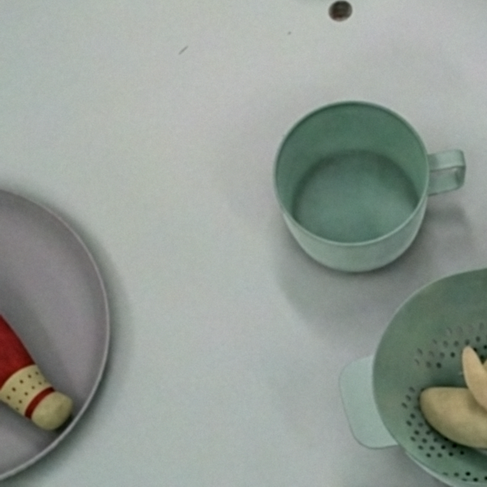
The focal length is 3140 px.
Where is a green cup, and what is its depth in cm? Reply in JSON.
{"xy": [368, 194], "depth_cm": 256.8}
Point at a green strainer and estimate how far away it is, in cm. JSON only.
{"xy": [379, 417], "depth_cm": 239.5}
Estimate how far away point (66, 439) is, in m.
2.498
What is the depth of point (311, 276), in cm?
254.6
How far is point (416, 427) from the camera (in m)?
2.478
